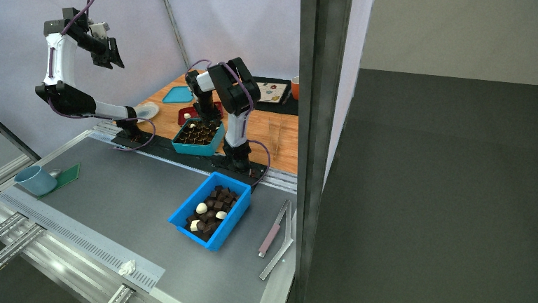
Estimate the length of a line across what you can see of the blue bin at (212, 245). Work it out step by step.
True span ≈ 16.3 cm
Edges: (192, 192), (235, 223)
Span in the image = √((235 − 192)² + (223 − 192)²) = 53 px
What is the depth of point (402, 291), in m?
1.176
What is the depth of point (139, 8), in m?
1.251
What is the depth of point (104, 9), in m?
1.097
